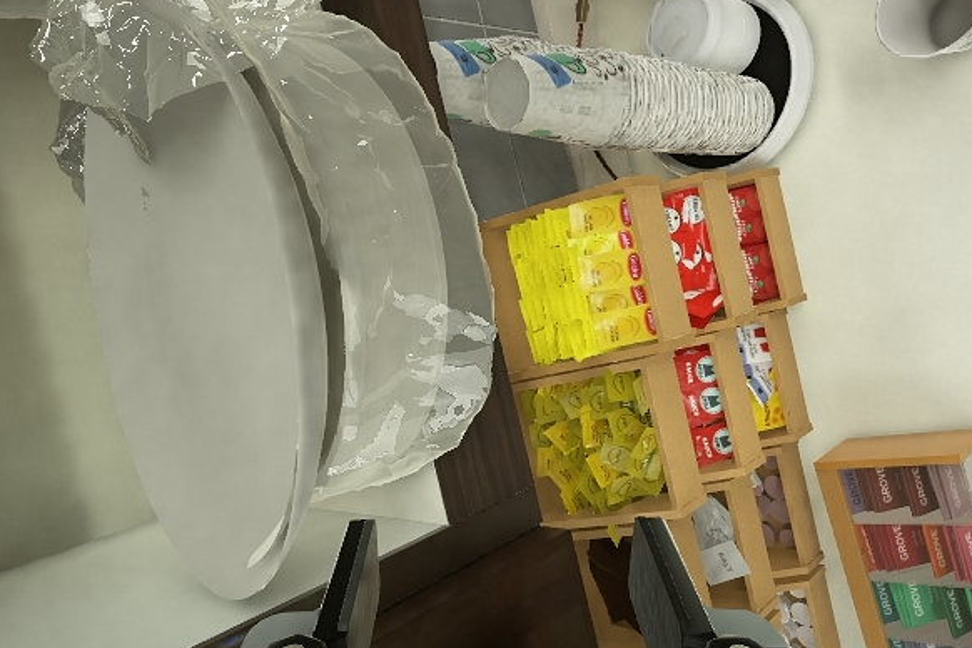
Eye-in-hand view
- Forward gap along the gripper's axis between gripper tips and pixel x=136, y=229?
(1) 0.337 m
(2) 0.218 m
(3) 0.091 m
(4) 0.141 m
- 2
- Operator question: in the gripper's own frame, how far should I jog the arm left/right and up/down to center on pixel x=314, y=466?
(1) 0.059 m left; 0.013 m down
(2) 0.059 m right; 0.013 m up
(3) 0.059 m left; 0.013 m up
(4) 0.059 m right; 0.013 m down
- 1
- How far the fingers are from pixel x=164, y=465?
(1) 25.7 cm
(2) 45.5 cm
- 1
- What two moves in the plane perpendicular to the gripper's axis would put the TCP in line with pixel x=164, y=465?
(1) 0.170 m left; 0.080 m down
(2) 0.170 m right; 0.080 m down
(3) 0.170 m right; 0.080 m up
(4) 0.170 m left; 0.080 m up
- 1
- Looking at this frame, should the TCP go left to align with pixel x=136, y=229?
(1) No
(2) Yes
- 2
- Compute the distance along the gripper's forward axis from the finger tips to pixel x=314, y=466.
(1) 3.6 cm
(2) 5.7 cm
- 2
